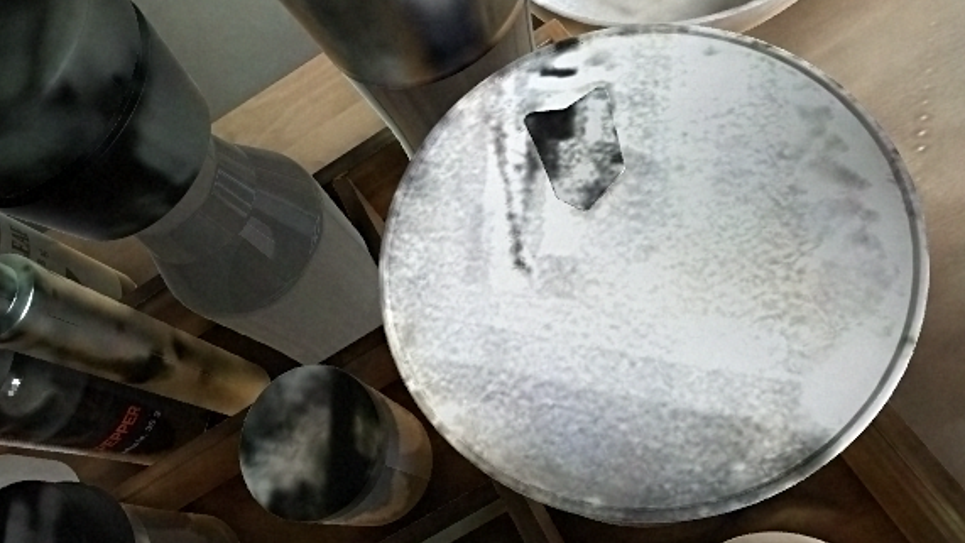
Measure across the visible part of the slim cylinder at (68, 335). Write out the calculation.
True size ≈ 2.3 cm
Edge pixels: (60, 365), (83, 286)
Apparent size = √((83 − 60)² + (365 − 286)²) = 82 px
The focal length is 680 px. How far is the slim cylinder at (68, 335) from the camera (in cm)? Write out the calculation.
Distance = focal length × true size ÷ apparent size = 680 × 2.3 ÷ 82 = 19.1 cm
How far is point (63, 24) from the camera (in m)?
0.12
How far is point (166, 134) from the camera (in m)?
0.14
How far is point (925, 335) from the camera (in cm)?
22.2
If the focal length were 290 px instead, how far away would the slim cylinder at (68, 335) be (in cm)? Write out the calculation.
Distance = focal length × true size ÷ apparent size = 290 × 2.3 ÷ 82 = 8.1 cm
